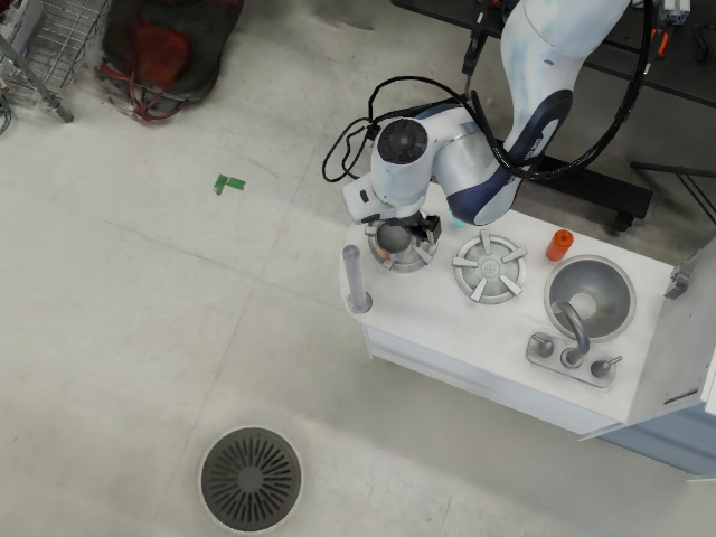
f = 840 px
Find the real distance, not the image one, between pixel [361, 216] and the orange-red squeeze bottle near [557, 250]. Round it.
About 40 cm

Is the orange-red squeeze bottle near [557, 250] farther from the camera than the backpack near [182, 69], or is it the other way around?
The backpack

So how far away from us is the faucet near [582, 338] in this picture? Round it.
About 135 cm

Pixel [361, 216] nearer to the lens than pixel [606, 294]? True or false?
True

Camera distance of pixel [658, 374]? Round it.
About 137 cm

